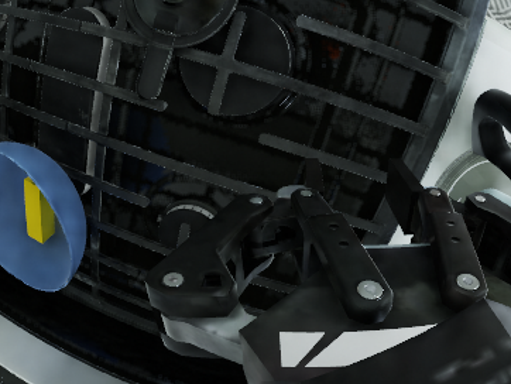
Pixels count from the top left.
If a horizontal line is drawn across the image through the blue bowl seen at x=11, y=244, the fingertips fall above it.
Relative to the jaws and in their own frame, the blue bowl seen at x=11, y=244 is 0.364 m left, 0.145 m down and 0.079 m forward.
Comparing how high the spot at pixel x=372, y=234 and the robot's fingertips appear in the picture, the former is lower.
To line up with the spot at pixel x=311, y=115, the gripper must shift left.
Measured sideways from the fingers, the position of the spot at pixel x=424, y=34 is 0.091 m right.
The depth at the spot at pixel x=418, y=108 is 0.300 m.
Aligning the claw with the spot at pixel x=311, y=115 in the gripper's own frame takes 0.012 m left and 0.010 m down.
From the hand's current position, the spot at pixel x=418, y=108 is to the right.
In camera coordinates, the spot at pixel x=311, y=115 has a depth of 0.337 m.
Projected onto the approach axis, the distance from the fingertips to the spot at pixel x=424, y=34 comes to 0.147 m.
